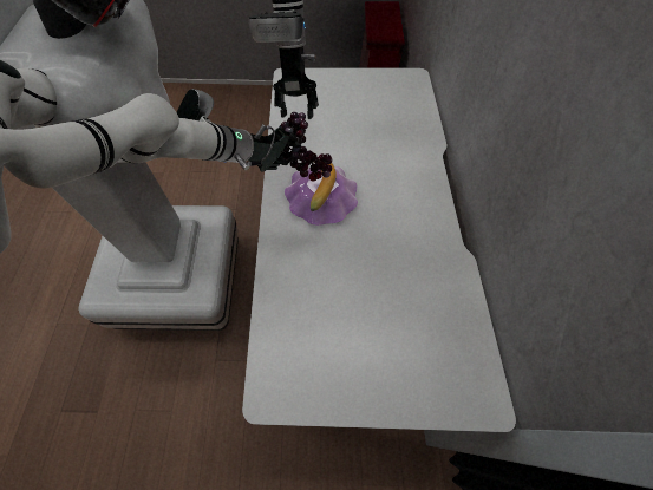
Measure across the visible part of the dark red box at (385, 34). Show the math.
Physical size ~ 18.4 cm
Opposite edges: (363, 34), (403, 34)
Size in the image = 403 - 363 = 40 px
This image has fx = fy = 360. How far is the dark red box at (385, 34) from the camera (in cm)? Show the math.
Depth = focal length * physical size / size in the image = 360 * 18.4 / 40 = 165.6 cm
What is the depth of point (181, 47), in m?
2.261
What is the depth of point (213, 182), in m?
2.040
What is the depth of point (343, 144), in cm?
120.4
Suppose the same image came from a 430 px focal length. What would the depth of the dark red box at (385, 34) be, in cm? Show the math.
Depth = focal length * physical size / size in the image = 430 * 18.4 / 40 = 197.8 cm
